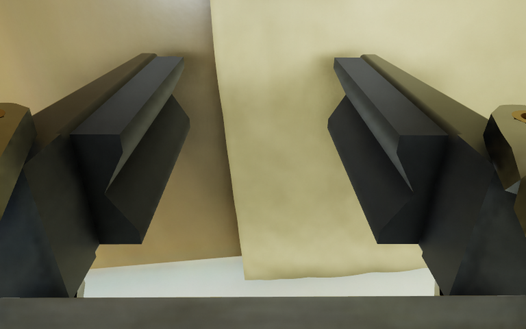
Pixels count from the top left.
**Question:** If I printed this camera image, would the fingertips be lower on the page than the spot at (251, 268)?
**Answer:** no

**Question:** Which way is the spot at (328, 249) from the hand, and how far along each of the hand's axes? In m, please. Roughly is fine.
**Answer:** right 0.03 m, down 0.09 m and forward 0.03 m

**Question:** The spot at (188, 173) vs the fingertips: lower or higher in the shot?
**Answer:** lower

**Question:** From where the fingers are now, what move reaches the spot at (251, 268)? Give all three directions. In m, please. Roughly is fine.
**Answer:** left 0.00 m, down 0.10 m and forward 0.03 m

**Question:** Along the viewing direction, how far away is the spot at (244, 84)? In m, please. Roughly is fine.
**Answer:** around 0.13 m

